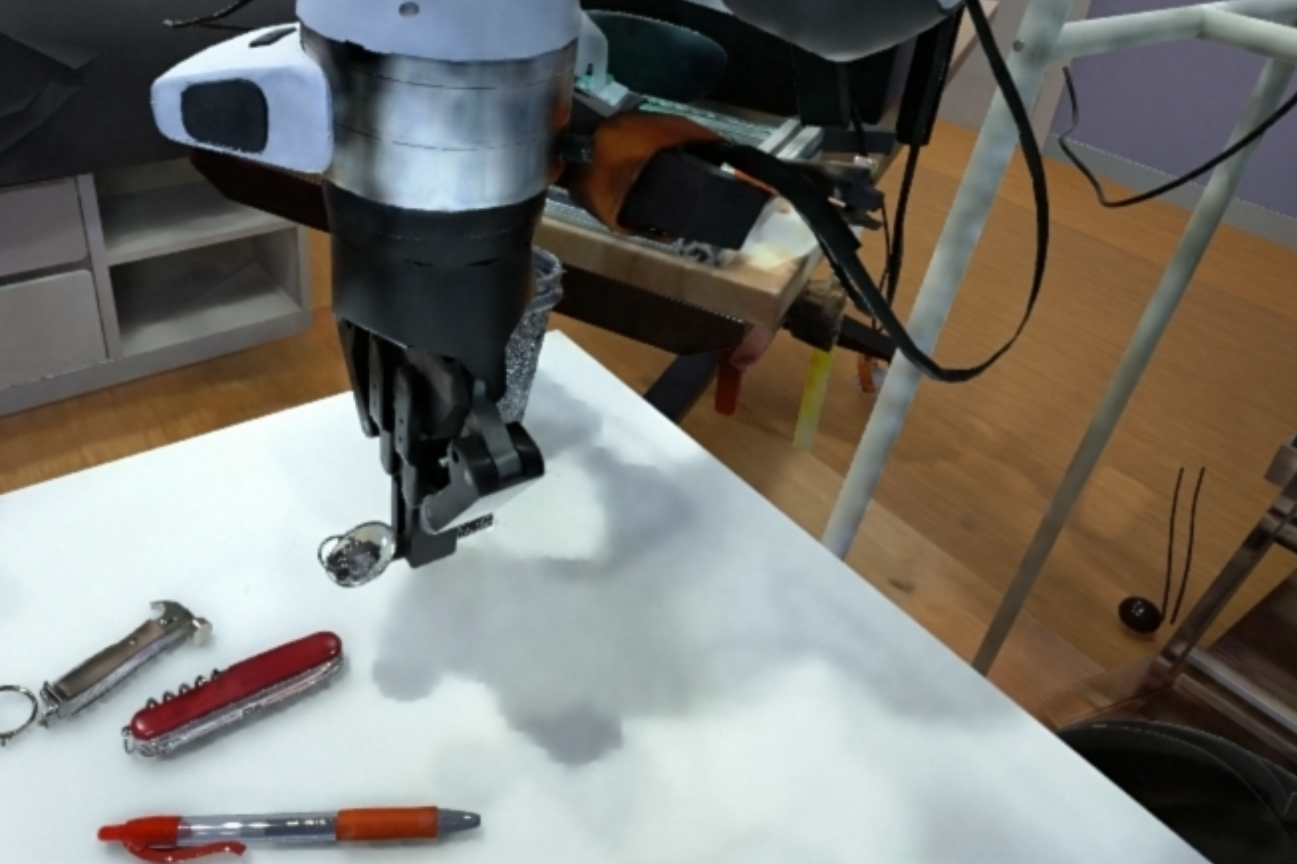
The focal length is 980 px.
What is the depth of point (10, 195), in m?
1.603
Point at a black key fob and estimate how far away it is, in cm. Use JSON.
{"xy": [356, 561], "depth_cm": 39.7}
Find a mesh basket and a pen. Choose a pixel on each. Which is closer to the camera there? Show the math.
Mesh basket: pixel (555, 294), depth ≈ 55.2 cm
Pen: pixel (340, 827), depth ≈ 37.9 cm
Depths: 37.9 < 55.2
Closer to the camera: pen
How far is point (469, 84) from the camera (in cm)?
27.8
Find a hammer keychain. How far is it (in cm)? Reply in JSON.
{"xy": [98, 676], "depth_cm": 42.6}
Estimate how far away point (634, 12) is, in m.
1.075
